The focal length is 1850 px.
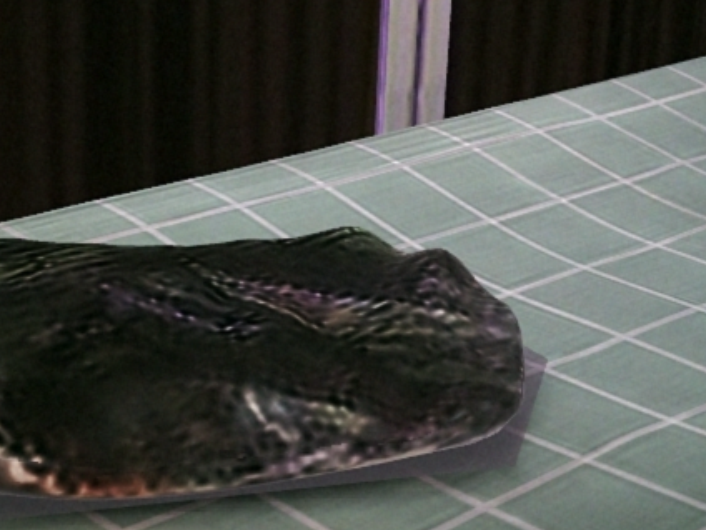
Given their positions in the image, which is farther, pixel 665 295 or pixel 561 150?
pixel 561 150

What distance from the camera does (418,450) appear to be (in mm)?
467

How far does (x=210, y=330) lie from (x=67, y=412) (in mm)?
49

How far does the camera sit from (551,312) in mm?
584

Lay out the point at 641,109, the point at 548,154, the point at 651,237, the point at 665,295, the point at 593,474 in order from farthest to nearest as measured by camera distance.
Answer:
the point at 641,109 → the point at 548,154 → the point at 651,237 → the point at 665,295 → the point at 593,474

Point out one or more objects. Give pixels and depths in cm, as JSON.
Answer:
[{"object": "black crumpled bag", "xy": [402, 335], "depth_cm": 49.2}]

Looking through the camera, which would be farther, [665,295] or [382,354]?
[665,295]

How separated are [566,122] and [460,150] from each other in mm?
65

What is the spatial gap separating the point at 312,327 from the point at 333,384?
0.025 meters

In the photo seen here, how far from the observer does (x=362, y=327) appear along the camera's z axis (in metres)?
0.493

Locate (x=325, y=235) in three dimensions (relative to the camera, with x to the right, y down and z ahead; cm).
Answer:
(-0.8, -0.8, 53.3)

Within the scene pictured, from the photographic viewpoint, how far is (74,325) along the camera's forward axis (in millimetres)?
470

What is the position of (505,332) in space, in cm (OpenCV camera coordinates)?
(4.3, 1.9, 51.4)

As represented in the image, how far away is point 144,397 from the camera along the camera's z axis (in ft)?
1.500

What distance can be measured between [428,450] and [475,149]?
0.820 feet

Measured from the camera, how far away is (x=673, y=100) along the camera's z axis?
0.783 metres

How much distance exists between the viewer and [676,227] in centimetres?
66.7

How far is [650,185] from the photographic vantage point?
2.305 ft
